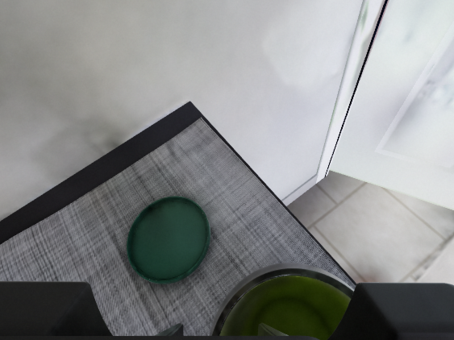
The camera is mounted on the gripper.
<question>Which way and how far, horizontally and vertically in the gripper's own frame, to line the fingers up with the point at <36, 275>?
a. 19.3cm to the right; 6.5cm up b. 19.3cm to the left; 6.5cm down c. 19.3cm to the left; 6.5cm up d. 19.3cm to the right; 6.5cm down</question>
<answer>b</answer>
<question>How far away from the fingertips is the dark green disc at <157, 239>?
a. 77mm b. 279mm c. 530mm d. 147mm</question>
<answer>d</answer>
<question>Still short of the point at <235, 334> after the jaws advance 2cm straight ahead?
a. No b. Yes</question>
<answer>b</answer>
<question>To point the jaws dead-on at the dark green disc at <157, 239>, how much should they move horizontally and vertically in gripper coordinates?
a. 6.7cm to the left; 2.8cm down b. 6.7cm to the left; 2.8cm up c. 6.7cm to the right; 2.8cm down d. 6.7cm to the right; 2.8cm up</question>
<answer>a</answer>
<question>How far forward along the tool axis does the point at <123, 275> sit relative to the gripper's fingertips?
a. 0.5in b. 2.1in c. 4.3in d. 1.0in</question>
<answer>c</answer>
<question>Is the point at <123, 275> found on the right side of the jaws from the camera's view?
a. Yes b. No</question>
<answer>b</answer>
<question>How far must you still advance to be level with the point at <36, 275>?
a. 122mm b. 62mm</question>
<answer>a</answer>
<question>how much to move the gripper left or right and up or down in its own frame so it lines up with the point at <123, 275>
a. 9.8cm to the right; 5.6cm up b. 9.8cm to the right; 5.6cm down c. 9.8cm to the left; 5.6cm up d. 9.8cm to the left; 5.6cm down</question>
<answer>d</answer>
